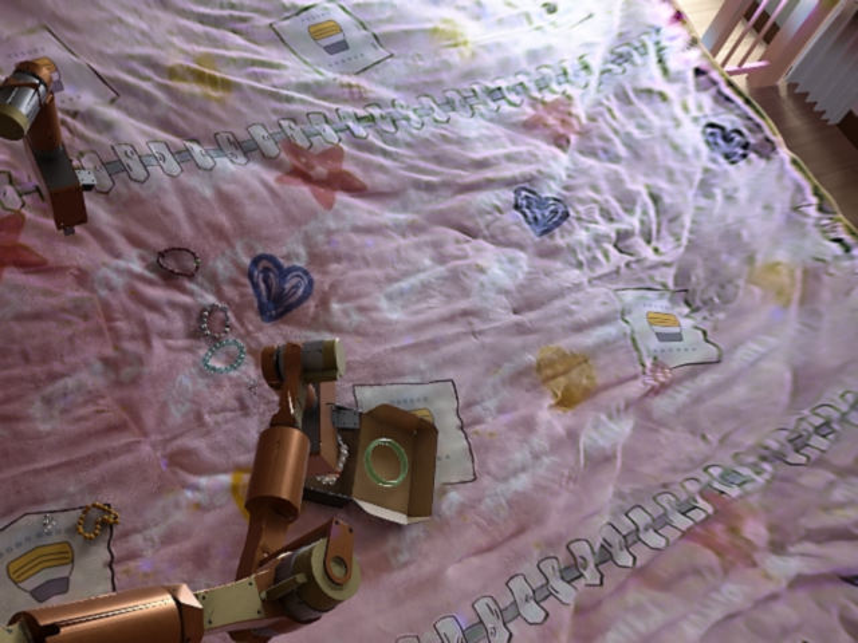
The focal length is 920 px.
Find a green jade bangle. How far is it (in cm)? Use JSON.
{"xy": [405, 469], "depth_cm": 144.6}
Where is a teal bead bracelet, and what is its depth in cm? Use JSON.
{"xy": [223, 370], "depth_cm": 147.1}
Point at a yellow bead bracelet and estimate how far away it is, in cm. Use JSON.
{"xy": [106, 517], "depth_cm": 129.0}
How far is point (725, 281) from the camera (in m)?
1.884
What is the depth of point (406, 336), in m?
1.592
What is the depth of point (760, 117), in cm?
218.2
